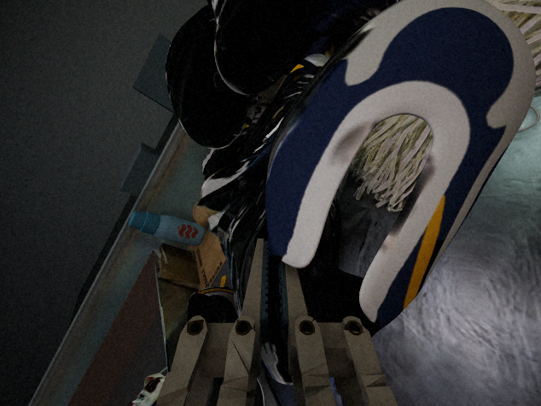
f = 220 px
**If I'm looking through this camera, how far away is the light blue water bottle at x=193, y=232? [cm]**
65 cm.

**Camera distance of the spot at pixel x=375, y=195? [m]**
0.31 m.

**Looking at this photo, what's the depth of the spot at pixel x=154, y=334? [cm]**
68 cm.

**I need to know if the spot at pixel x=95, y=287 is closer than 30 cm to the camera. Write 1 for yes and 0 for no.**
0

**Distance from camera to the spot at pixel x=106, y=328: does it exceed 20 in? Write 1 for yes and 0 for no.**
1

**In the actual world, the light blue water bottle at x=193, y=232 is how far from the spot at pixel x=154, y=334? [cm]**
35 cm.

